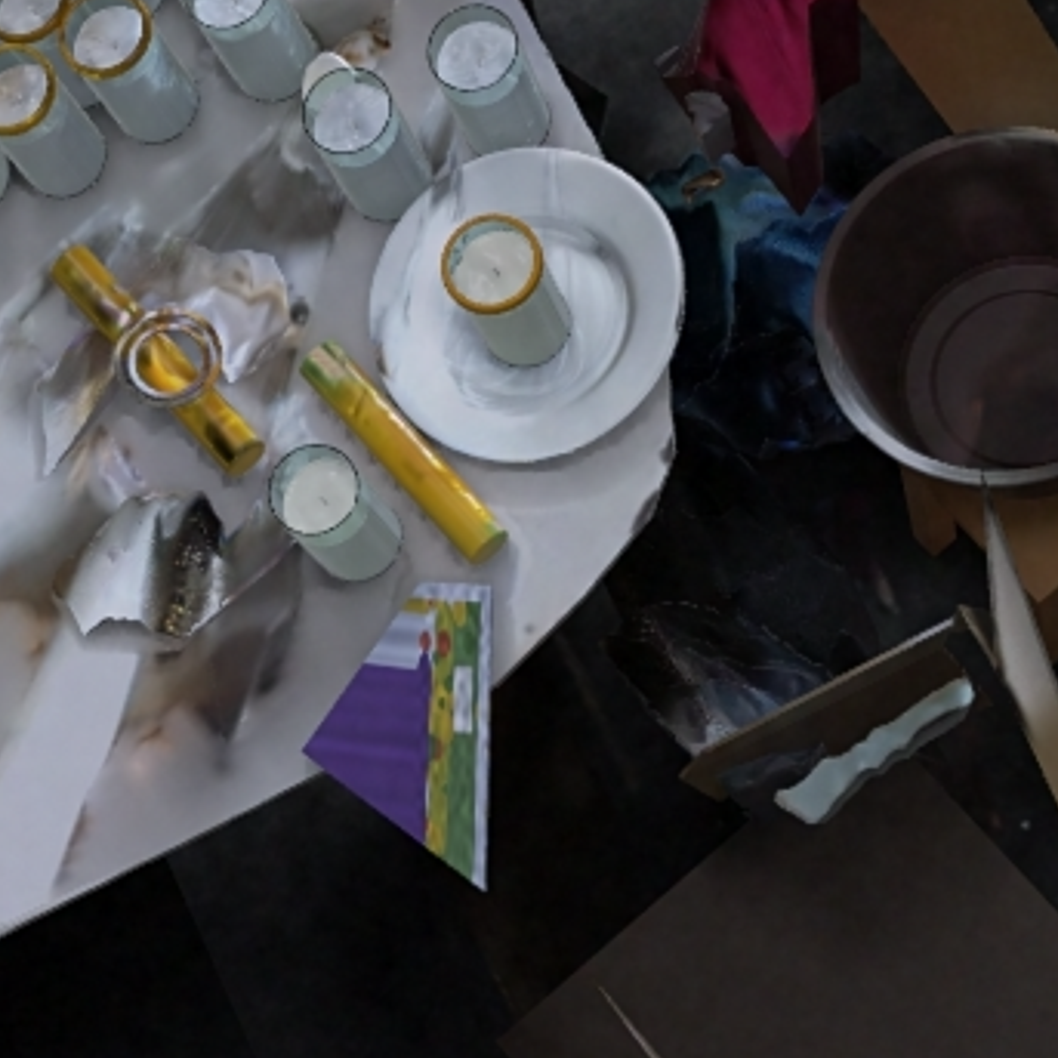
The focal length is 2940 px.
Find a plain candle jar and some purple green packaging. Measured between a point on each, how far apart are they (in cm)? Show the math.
Plain candle jar: pixel (504, 103), depth ≈ 221.4 cm
Purple green packaging: pixel (399, 735), depth ≈ 220.3 cm
Difference in the image plane ≈ 48.3 cm
Depth difference = 221.4 - 220.3 = 1.1 cm
Distance = √(difference in the image plane² + depth difference²) = √(48.3² + 1.1²) = 48.3 cm
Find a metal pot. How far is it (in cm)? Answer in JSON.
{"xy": [963, 350], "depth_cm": 260.5}
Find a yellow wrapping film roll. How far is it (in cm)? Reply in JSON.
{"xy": [75, 272], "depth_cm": 233.6}
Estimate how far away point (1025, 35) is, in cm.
244.4
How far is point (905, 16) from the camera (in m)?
2.39
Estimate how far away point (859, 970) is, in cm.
276.3
